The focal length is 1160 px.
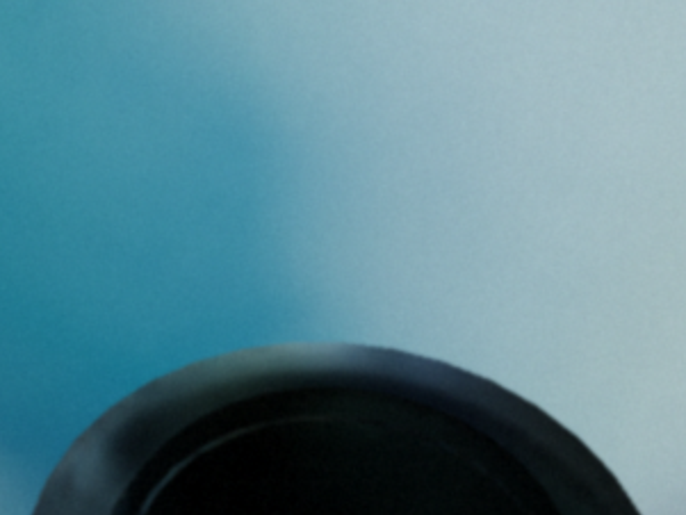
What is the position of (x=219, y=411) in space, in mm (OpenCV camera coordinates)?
(-13, 16, 123)

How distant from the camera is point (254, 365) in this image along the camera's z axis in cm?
13.1

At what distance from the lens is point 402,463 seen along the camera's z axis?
13.0 centimetres

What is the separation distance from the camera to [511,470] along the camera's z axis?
12.1 centimetres

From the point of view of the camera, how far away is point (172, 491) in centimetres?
12.1

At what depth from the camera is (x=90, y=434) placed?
0.391ft

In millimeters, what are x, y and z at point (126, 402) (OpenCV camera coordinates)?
(-23, 15, 123)

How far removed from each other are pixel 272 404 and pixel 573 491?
32 mm

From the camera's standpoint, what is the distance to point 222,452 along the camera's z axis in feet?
0.411

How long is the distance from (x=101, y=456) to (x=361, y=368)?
0.103 ft

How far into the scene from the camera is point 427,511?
0.131m

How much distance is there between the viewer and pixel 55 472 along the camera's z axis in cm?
11.4

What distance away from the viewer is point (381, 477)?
5.18 inches

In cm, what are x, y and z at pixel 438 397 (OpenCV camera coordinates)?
(1.0, 1.5, 13.0)
